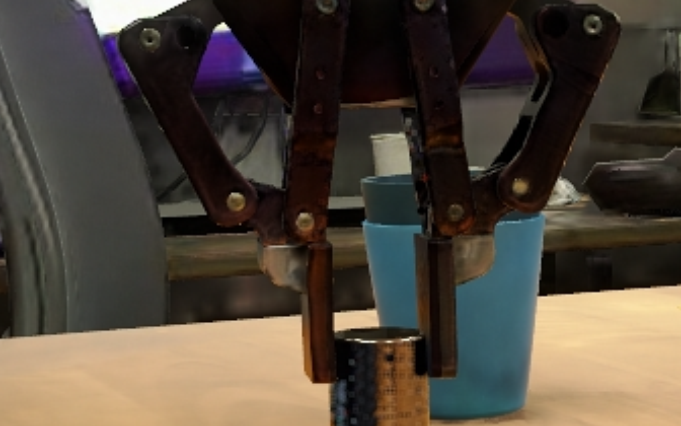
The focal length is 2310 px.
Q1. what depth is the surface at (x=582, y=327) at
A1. 125.6 centimetres

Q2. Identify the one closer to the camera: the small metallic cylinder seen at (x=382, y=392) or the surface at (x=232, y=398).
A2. The small metallic cylinder seen at (x=382, y=392)

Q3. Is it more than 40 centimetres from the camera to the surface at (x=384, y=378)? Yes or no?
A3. Yes

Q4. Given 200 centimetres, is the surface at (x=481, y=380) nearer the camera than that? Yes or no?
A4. Yes

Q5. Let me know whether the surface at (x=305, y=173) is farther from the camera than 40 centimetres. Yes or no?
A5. Yes

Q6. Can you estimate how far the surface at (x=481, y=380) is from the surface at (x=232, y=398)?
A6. 14.5 centimetres

